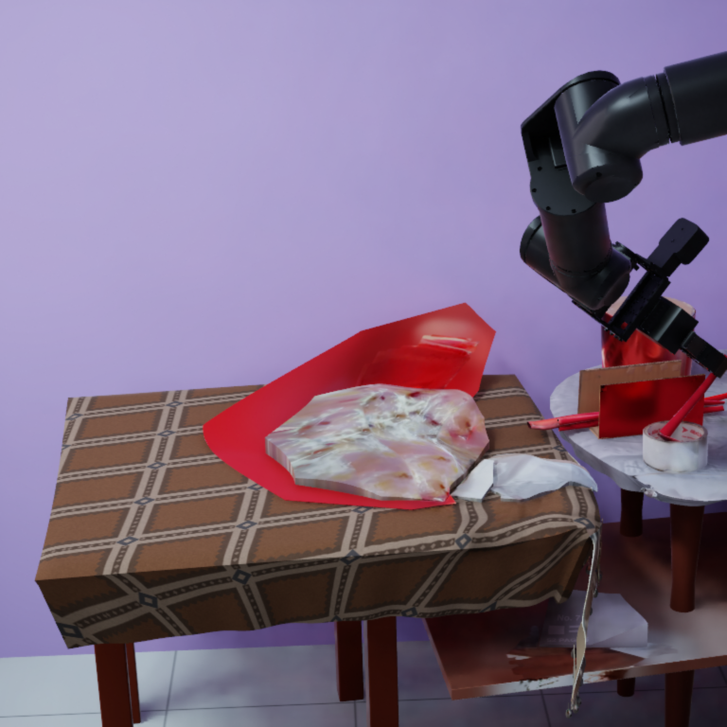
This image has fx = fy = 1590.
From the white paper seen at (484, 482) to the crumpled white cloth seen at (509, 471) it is 0.04 metres.
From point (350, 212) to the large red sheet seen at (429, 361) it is 0.28 metres.
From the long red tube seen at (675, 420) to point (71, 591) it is 0.83 metres.
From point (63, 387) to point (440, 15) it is 0.84 metres.
